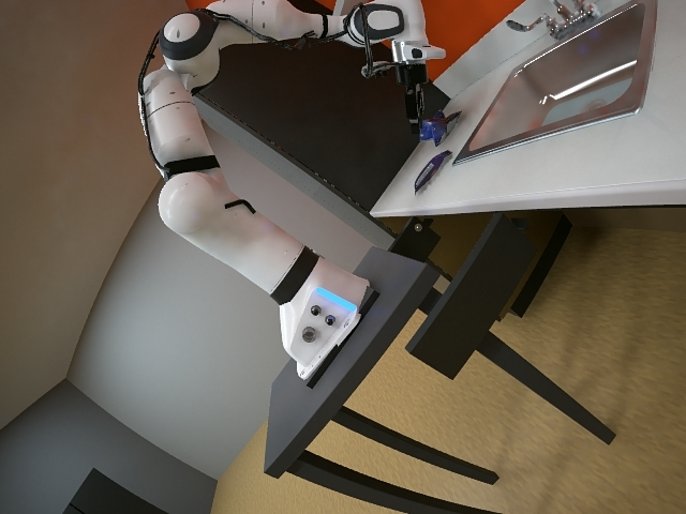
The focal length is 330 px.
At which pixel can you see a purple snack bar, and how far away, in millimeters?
(422, 181), 756 millimeters

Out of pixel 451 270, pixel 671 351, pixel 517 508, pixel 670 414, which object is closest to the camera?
pixel 670 414

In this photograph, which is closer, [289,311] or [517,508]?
[289,311]

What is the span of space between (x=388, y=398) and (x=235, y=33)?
1.983 meters

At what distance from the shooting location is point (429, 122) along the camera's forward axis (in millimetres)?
891

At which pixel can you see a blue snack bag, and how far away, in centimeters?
[441,129], 86.1 centimeters

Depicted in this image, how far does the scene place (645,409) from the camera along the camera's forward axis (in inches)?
23.45

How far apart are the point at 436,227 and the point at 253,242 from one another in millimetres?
887

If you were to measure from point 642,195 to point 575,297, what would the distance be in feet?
3.930

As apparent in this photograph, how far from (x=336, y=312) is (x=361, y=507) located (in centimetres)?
148.0

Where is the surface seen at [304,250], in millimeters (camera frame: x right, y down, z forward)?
(-67, -12, 572)

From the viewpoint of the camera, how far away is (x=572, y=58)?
485 mm

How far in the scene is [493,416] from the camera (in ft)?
3.760

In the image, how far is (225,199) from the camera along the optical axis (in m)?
0.490

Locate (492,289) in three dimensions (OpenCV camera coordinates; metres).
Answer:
(0.223, 0.049, 0.452)

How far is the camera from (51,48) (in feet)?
3.024

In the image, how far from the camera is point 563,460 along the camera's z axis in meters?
0.745

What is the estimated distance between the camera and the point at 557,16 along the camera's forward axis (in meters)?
0.529

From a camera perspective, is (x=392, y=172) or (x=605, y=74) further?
(x=392, y=172)
